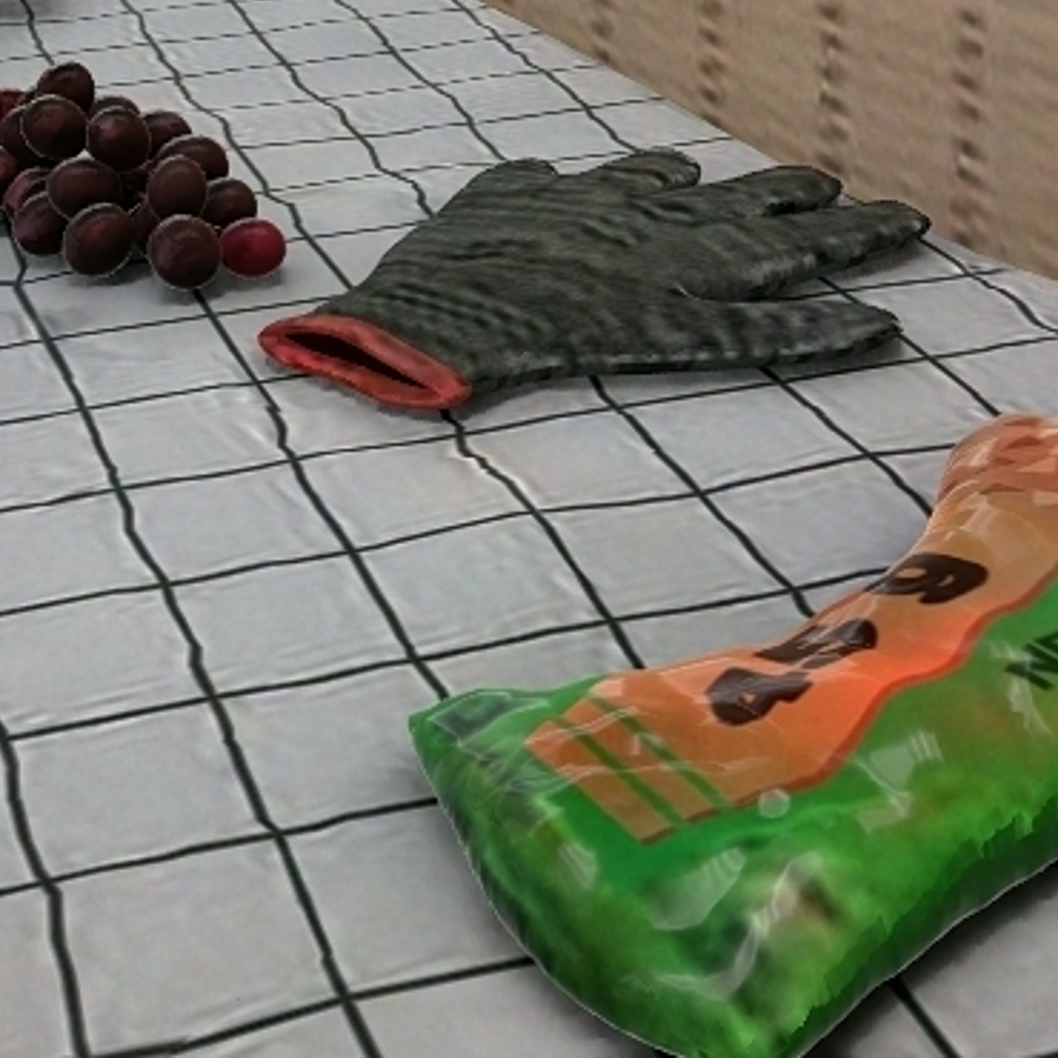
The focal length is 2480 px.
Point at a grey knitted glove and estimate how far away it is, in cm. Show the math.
Pixel: (596, 287)
Endpoints: (323, 303), (928, 227)
Size in the image = √((928 − 323)² + (303 − 227)²) = 610 px
Real size ≈ 15.9 cm
Depth = focal length × real size ÷ size in the image = 2480 × 15.9 ÷ 610 = 64.6 cm
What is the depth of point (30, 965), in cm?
37.1
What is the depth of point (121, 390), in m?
0.577
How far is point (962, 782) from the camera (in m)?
0.367
